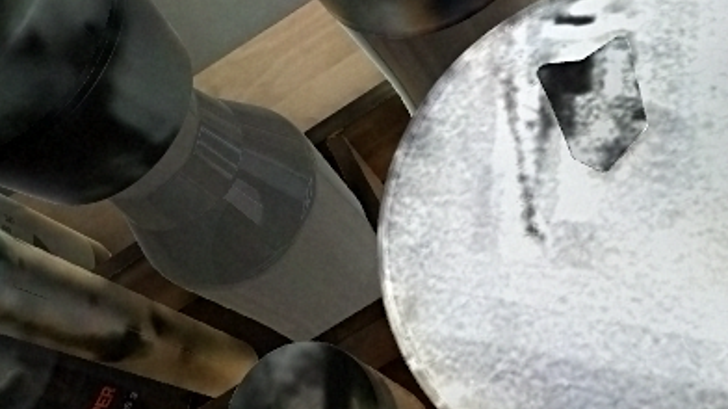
Q: Has the slim cylinder at pixel (64, 302) got more than 30 cm of space between it and the camera? (yes/no)
A: No.
Q: Depth reading at pixel (99, 39)? [cm] A rough figure will do.
A: 13 cm.
Q: What depth would a depth sensor at the camera report for pixel (246, 84)? [cm] A rough figure will do.
A: 35 cm.
Q: From the camera, how far is pixel (17, 235)? [cm] A rough figure will do.
A: 28 cm.
